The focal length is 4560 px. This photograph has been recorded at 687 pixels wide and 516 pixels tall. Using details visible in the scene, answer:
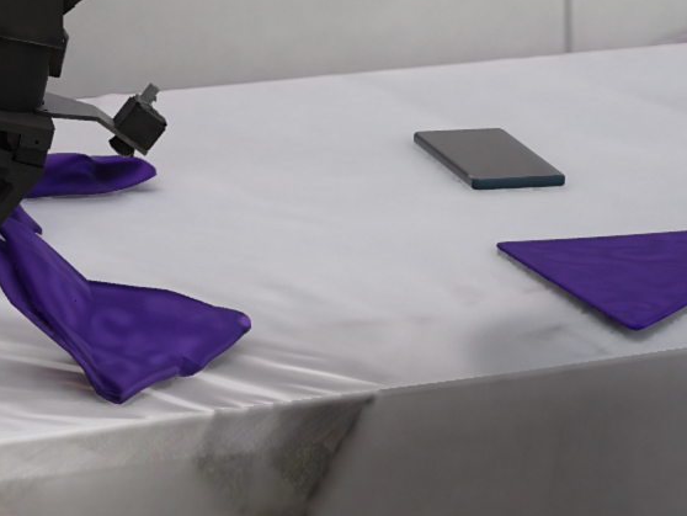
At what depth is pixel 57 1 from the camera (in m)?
2.736

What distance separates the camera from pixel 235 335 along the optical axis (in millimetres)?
2869

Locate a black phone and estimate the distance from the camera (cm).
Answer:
(477, 161), 335.5 cm

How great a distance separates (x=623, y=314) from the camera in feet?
9.706

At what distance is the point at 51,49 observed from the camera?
276.8cm

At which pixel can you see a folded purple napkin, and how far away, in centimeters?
(650, 265), 309.7 centimeters

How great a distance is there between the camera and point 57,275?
2.818 m

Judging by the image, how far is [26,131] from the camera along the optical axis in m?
2.744

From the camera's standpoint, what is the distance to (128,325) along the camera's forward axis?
283.5 cm

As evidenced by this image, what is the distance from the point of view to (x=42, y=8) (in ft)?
8.975

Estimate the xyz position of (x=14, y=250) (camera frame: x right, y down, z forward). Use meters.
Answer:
(-0.202, -0.005, 2.799)

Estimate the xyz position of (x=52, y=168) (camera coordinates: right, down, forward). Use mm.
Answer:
(-209, -64, 3267)

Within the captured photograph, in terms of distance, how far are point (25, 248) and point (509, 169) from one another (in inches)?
24.40

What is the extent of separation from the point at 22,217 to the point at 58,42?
396mm
